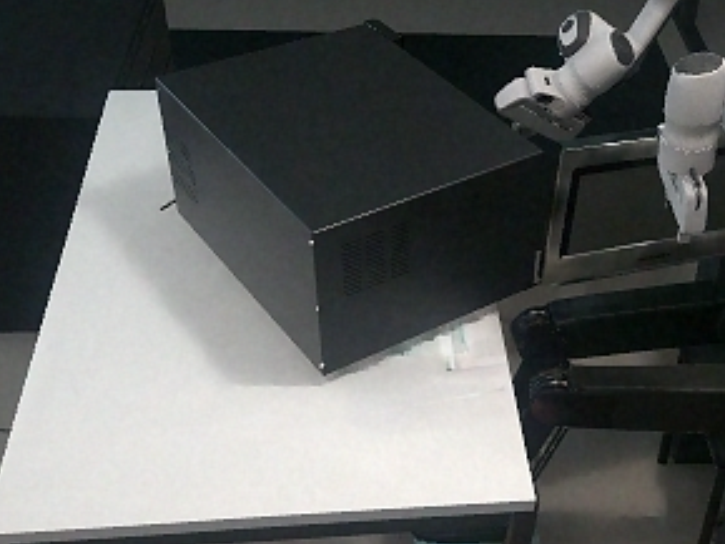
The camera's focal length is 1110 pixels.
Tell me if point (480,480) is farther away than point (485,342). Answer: no
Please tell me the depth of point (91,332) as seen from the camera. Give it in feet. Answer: 6.8 ft
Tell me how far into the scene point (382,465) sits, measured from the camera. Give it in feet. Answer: 5.9 ft
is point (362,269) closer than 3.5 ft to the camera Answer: no
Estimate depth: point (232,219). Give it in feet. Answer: 6.7 ft
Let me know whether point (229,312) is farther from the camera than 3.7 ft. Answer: yes
